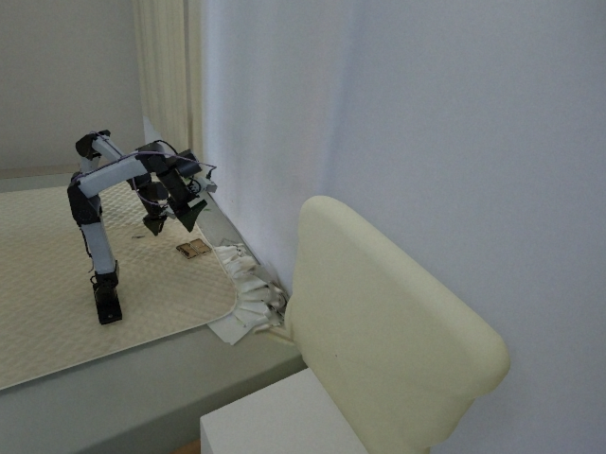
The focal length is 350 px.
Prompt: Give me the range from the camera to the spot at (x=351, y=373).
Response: About 36.8in from the camera.

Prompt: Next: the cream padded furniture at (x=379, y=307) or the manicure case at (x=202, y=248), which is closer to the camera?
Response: The nearer one is the cream padded furniture.

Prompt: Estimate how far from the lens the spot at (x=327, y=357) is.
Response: The spot at (x=327, y=357) sits about 40.4in away.

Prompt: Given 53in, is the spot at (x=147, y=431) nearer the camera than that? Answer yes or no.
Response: yes

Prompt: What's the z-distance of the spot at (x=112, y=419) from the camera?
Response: 36.0in or so.

